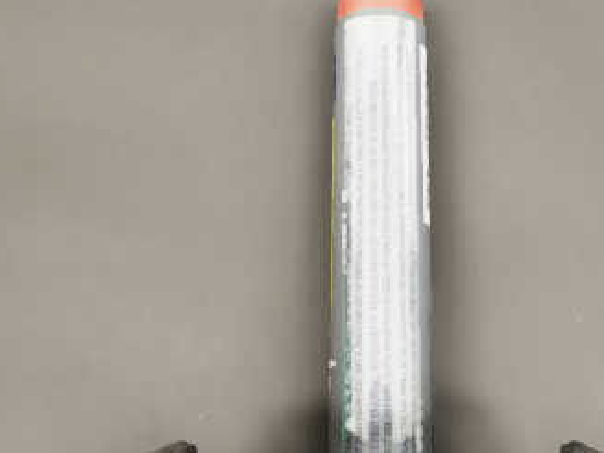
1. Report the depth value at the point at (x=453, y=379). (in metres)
about 0.139 m
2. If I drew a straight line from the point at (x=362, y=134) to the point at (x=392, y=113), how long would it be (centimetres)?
about 0.6 cm
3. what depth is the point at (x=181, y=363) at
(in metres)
about 0.145 m
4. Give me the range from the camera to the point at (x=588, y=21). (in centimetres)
about 15.0 cm
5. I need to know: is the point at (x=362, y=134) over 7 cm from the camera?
yes
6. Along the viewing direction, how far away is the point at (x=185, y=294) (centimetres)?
about 14.7 cm
